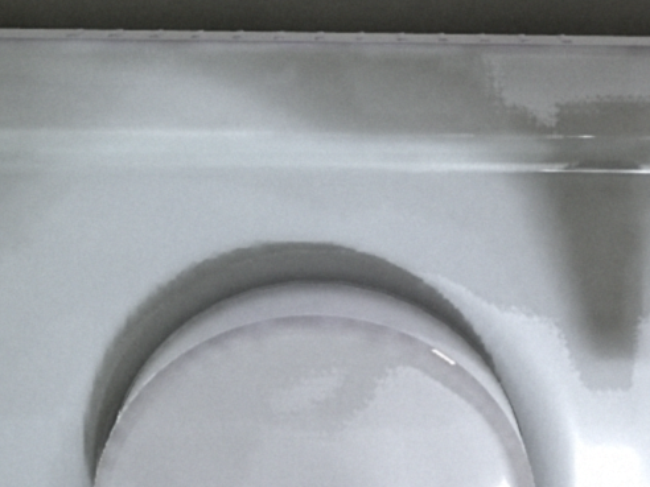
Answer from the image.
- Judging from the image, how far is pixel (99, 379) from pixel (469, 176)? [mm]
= 49
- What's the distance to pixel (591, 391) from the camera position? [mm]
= 162
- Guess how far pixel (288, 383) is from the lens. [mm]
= 150
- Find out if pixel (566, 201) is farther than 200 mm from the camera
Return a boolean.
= False
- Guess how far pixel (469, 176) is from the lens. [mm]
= 156
